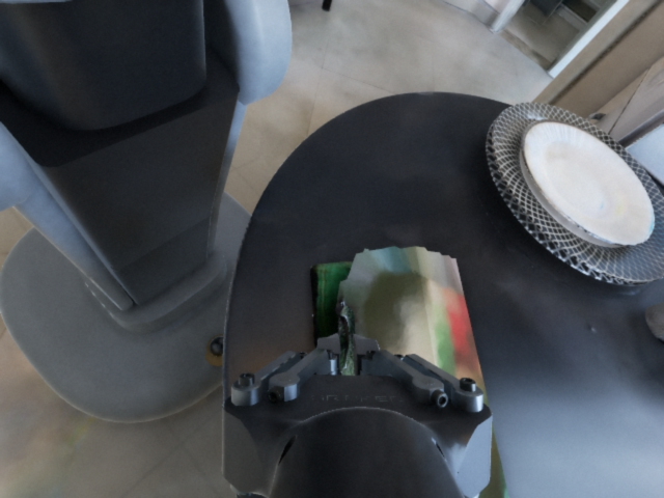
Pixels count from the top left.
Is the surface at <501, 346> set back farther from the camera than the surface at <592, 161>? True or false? False
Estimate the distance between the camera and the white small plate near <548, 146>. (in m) 0.430 m
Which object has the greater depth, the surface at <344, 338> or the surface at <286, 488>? The surface at <344, 338>
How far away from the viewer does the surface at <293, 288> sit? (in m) 0.278 m
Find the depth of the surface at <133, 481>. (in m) 0.770 m
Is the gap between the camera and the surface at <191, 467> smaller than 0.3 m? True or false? False
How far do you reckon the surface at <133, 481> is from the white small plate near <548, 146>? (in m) 1.065 m
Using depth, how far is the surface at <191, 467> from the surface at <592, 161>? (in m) 1.027 m
